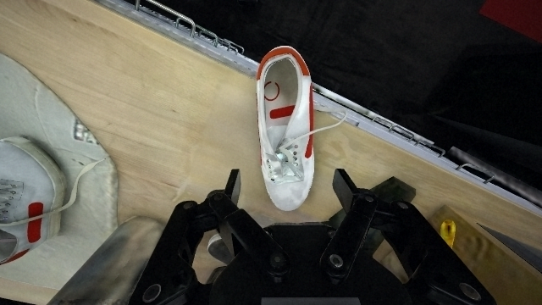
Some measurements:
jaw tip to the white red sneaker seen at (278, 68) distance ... 5.2 inches
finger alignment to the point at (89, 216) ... left 14.9 inches, then down 6.9 inches
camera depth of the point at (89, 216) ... 13.8 inches
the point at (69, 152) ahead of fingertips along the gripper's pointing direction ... 4.2 inches
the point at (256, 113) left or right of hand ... left
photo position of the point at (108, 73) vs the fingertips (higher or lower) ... higher
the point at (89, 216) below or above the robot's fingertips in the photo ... below
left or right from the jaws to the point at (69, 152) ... left
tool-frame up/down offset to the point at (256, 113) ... up 1.2 inches
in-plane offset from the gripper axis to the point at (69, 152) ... left 13.5 inches, then down 1.3 inches
